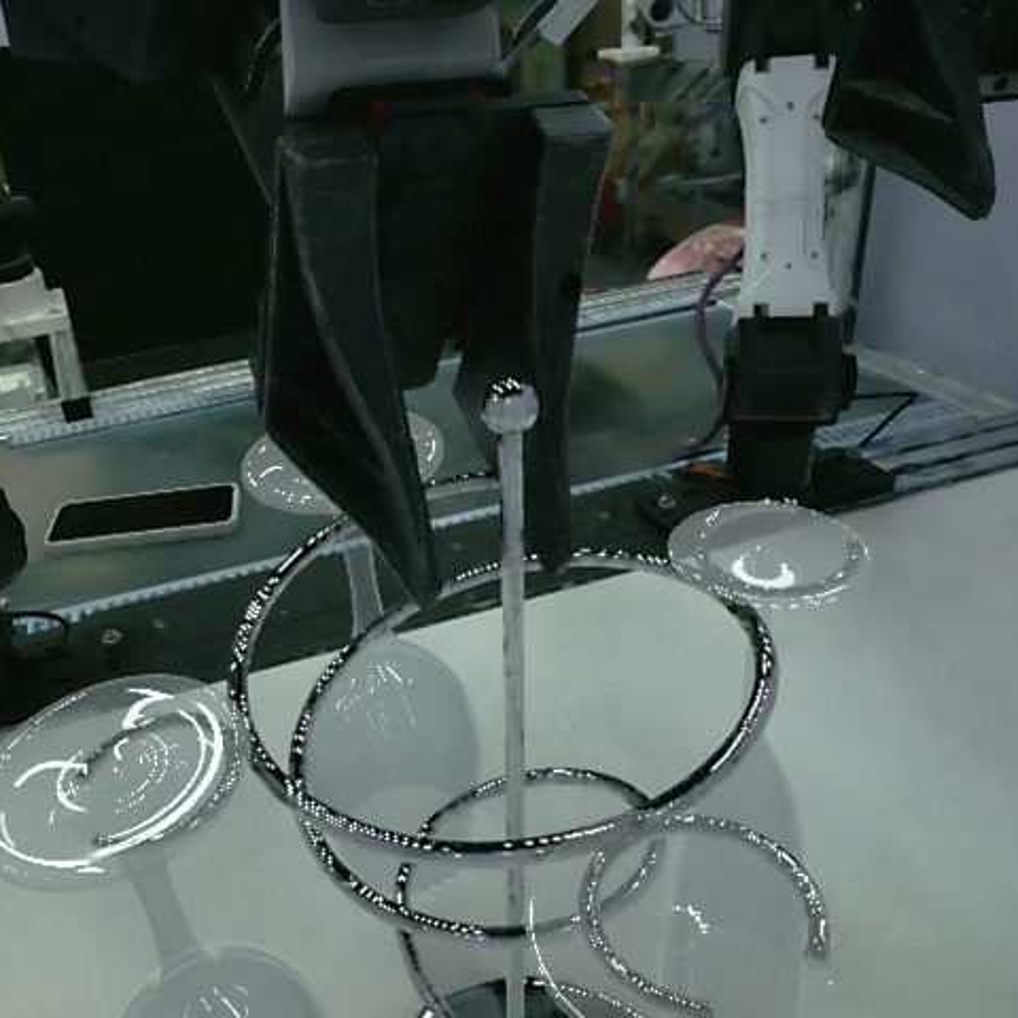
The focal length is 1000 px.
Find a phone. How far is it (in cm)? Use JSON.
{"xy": [113, 520], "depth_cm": 85.9}
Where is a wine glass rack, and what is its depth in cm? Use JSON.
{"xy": [518, 991], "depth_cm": 34.8}
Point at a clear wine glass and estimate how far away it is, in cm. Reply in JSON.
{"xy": [141, 747], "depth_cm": 25.9}
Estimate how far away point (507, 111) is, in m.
0.25
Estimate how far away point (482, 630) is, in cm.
68.7
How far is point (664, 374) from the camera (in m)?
1.06
